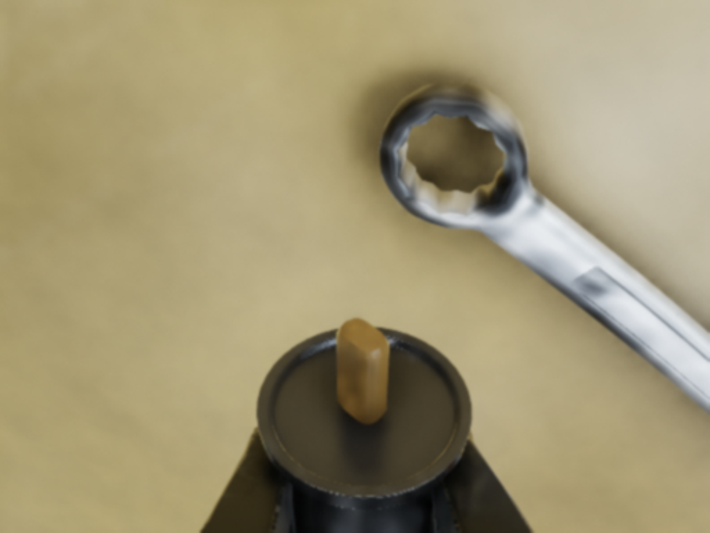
The camera is separated from the spot at pixel (149, 145) by 13.7 cm.
Relative to the camera, the dark grey flanged cylinder at (339, 390) sits at a depth of 10.1 cm.
The silver combination wrench at (623, 310) sits 14.0 cm from the camera.
The spot at pixel (172, 458) has a depth from the camera of 18.4 cm.
Of the spot at pixel (376, 425) and the spot at pixel (560, 121), the one in front from the camera's view is the spot at pixel (376, 425).
Depth comparison of the spot at pixel (85, 79) and the spot at pixel (97, 267): the farther is the spot at pixel (97, 267).
Along the camera's viewing axis, the spot at pixel (468, 145) is 13.5 cm out.
